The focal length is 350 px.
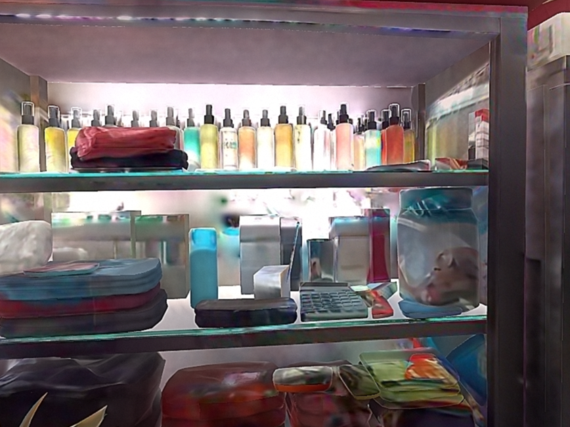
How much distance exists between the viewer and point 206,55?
698mm

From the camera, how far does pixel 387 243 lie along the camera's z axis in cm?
83.4

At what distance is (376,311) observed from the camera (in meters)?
0.625

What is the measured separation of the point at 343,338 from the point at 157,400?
15.42 inches

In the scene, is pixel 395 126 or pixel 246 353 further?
pixel 246 353

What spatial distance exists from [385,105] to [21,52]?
812 mm

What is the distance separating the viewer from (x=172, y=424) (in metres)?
0.587

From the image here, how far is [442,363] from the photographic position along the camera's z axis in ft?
2.315

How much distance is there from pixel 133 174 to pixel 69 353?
305mm

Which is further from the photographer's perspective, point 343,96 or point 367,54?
point 343,96

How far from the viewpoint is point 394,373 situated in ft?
2.199

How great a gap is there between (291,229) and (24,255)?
51.4 centimetres

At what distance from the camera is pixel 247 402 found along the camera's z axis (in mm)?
600

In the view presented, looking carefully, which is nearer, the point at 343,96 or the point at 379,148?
the point at 379,148

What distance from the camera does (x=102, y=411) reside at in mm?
324

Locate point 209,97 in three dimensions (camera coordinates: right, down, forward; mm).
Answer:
(-186, -287, 866)

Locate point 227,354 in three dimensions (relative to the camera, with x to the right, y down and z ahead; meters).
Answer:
(-0.146, 0.355, 0.894)
